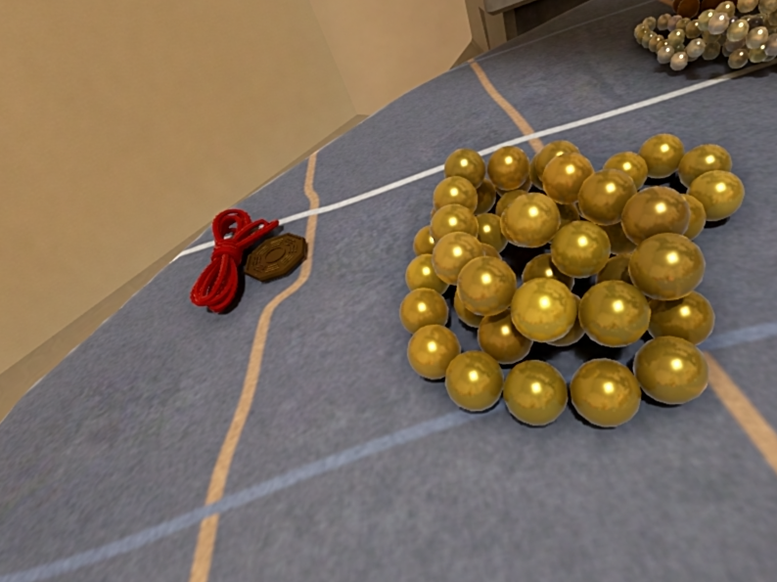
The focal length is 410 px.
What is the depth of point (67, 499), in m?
0.093
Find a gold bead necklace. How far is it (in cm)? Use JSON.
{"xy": [548, 286], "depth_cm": 6.7}
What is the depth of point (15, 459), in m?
0.107
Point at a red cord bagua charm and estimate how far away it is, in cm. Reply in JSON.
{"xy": [222, 256], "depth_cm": 13.4}
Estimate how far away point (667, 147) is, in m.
0.103
